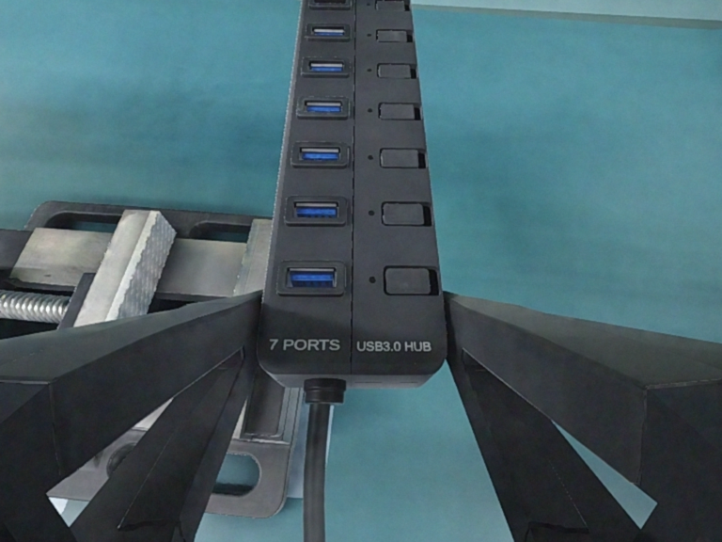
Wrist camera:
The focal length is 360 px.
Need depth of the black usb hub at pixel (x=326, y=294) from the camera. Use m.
Depth: 0.090 m.
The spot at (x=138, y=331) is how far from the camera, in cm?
Estimated at 5.2 cm.
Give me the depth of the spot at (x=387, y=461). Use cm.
About 18.6 cm.
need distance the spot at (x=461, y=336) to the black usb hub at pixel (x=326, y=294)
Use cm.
Approximately 3.4 cm.
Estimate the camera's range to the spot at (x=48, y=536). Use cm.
Its depth is about 3.5 cm.
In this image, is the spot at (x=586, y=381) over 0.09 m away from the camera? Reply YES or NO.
NO
